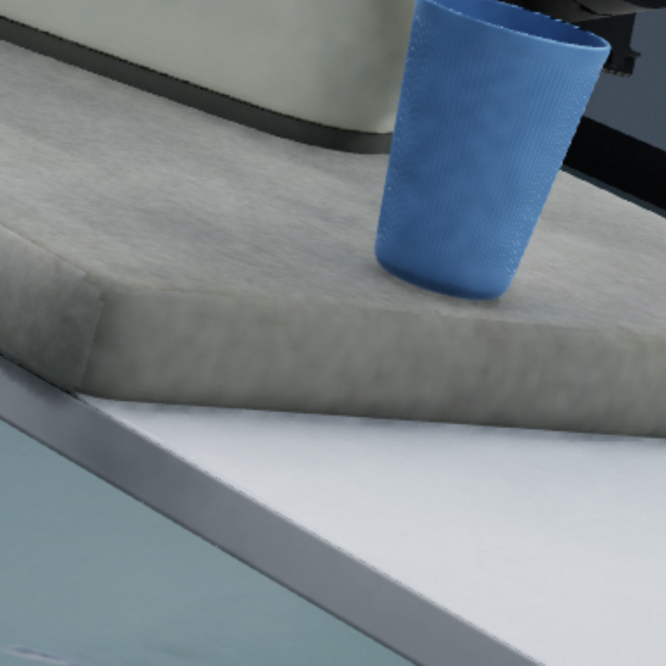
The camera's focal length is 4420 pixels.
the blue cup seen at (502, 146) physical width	0.07 m
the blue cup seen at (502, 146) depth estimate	1.75 m
